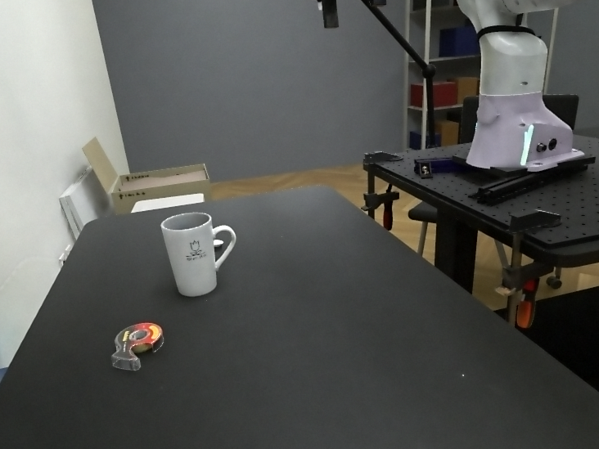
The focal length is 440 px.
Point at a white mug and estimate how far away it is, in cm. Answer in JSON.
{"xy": [190, 255], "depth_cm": 73.2}
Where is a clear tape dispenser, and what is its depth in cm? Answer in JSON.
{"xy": [147, 335], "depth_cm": 64.2}
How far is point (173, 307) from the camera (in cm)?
74.3
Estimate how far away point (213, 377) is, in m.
0.569
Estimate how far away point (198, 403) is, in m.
0.528
